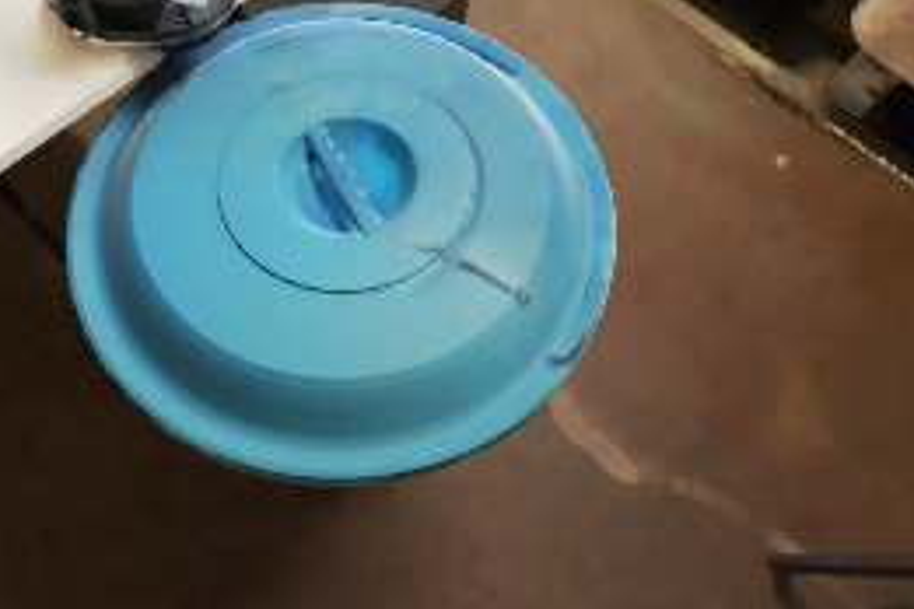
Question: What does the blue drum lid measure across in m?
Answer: ~0.566 m

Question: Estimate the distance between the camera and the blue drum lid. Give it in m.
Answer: ~0.580 m

